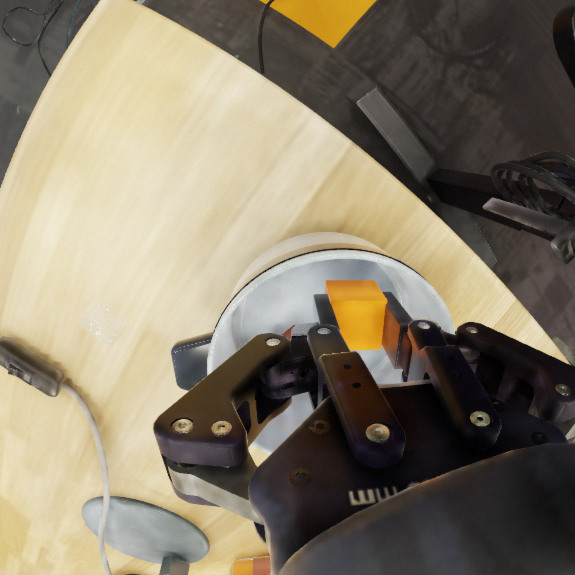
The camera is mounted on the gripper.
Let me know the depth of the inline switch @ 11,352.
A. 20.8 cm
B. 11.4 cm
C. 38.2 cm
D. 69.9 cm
A.
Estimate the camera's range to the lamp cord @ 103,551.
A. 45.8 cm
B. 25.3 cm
B.
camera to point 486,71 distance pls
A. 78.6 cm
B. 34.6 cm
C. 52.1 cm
A.
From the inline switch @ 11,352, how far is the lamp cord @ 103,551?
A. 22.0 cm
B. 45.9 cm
A.
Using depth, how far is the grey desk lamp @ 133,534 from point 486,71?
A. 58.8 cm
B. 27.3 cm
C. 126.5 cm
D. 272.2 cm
C.
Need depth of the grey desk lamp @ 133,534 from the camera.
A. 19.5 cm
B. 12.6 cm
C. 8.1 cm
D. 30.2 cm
D.
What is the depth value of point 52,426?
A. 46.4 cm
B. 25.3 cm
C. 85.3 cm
B.
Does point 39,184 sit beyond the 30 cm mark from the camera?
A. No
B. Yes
A.
